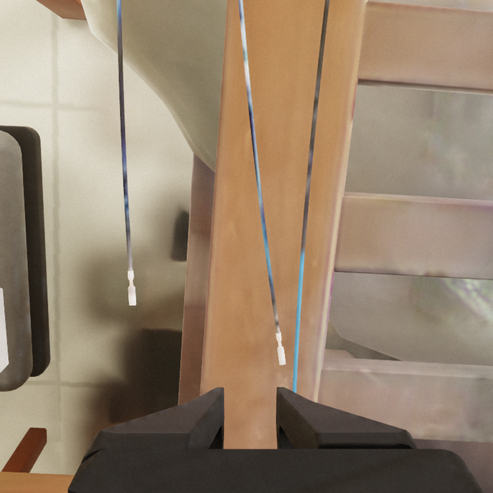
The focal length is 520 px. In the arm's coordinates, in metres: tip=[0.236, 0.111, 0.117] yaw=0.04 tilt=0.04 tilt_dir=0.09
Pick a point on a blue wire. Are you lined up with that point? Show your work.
Blue wire: pixel (127, 222)
Where the gripper would land: (245, 356)
Gap right in the picture ≈ -0.045 m
Gap up in the picture ≈ 0.057 m
Picture right, in the arm's axes = (cos(yaw), sin(yaw)) = (cos(0.04), sin(0.04)) = (0.999, 0.040)
Picture up, in the arm's axes = (-sin(yaw), cos(yaw)) = (-0.040, 0.999)
Move = gap right · picture right + gap up · picture up = -0.045 · (0.999, 0.040) + 0.057 · (-0.040, 0.999) = (-0.047, 0.055) m
New position = tip + move = (0.236, 0.111) + (-0.047, 0.055) = (0.189, 0.166) m
Distance to move = √((-0.047)² + 0.055²) = 0.072 m
Lined up (within 0.02 m)? 0.072 ≥ 0.02, so no
